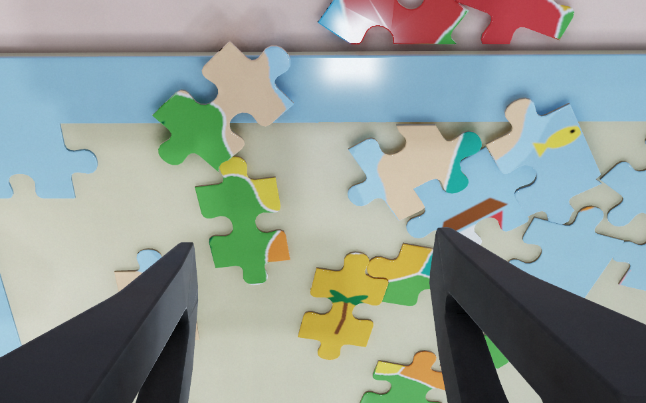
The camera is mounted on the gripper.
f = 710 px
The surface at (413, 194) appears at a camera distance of 0.187 m.
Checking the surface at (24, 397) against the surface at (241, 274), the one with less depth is the surface at (24, 397).
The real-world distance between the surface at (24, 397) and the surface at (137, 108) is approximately 0.106 m.
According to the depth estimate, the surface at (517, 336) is 0.099 m from the camera.
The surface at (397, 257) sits 0.198 m from the camera.
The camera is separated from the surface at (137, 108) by 0.171 m.
